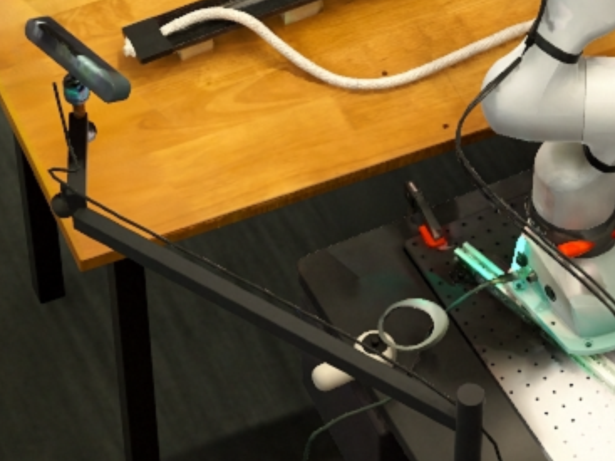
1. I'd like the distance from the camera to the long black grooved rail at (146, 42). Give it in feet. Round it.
About 15 ft.
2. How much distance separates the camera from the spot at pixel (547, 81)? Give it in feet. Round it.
The depth is 13 ft.
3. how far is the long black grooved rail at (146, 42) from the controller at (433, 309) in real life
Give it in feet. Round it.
2 ft
